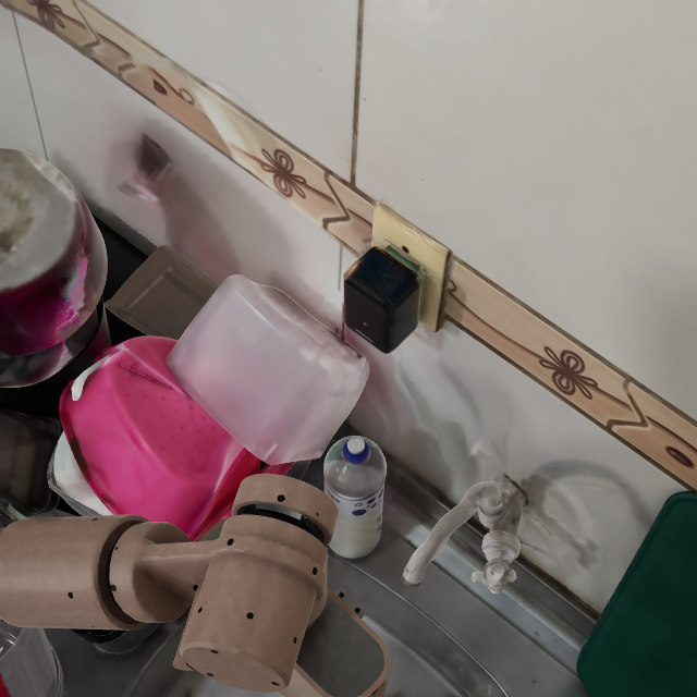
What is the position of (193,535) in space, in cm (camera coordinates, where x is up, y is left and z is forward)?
(-17.4, 14.4, 131.7)

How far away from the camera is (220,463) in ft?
4.232

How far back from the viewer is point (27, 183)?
50.06 inches

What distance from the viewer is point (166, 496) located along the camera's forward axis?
1276mm

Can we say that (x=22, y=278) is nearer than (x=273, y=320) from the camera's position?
Yes

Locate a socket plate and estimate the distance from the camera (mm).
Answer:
(417,247), 1159 mm

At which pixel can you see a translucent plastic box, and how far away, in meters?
[263,388], 1.314 meters

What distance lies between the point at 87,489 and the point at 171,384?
13.0cm

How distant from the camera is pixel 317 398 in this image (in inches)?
51.82

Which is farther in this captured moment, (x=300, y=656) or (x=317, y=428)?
(x=317, y=428)

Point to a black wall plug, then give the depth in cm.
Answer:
(376, 297), 115.7 cm

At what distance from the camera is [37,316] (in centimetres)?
126.2

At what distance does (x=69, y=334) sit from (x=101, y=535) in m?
0.542

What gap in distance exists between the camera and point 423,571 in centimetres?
116.2

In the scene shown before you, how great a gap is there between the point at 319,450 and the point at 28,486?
11.17 inches

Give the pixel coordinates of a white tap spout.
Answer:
[424,553]

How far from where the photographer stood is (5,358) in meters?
1.321

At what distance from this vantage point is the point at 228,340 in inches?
52.47

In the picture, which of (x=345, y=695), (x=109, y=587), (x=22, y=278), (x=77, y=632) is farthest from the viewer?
(x=77, y=632)

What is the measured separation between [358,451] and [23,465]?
1.090 feet

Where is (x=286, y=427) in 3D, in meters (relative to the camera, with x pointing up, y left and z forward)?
(-0.073, 0.057, 1.306)
